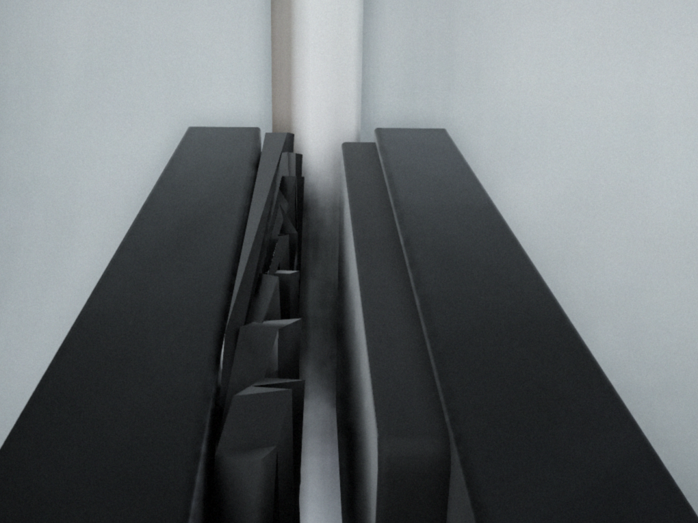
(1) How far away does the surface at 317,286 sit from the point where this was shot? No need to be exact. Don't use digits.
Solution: Eight centimetres
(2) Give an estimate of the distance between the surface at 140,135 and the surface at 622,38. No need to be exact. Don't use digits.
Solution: Six centimetres
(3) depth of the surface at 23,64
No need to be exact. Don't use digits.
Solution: Ten centimetres
